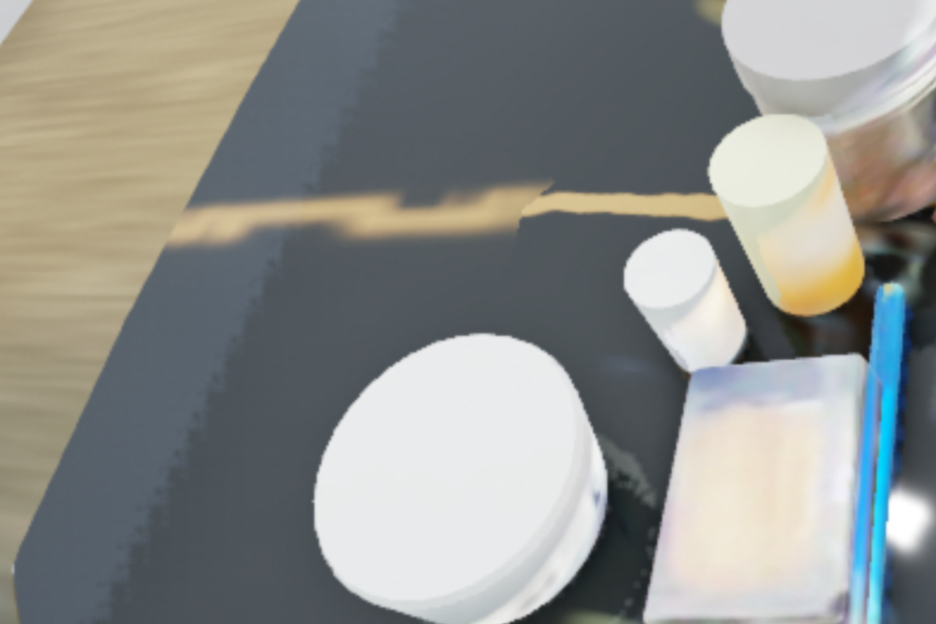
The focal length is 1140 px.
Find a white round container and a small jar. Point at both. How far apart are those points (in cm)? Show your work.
White round container: pixel (548, 575), depth ≈ 43.5 cm
Small jar: pixel (825, 267), depth ≈ 45.7 cm
Offset across the image ≈ 16.1 cm
Depth offset = 45.7 - 43.5 = 2.2 cm
Total distance = √(offset across the image² + depth offset²) = √(16.1² + 2.2²) = 16.2 cm
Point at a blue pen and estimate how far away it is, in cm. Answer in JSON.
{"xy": [884, 332], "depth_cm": 44.8}
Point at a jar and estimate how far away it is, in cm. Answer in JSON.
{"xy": [875, 58], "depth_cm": 41.7}
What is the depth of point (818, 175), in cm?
42.3
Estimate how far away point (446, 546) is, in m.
0.42
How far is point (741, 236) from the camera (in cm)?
45.3
